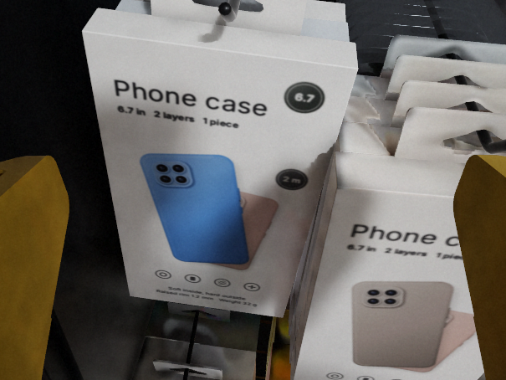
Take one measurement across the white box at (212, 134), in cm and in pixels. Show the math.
Actual size ≈ 8.7 cm
Endpoints: (97, 118), (332, 152)
Size in the image = √((332 - 97)² + (152 - 118)²) = 237 px
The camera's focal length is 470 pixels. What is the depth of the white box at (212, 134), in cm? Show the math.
Distance from the camera = focal length × actual size / size in the image = 470 × 8.7 / 237 = 17.3 cm
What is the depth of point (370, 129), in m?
0.172
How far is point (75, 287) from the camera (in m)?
0.243
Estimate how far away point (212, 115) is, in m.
0.167
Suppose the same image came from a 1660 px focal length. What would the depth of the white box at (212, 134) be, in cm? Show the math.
Distance from the camera = focal length × actual size / size in the image = 1660 × 8.7 / 237 = 60.9 cm
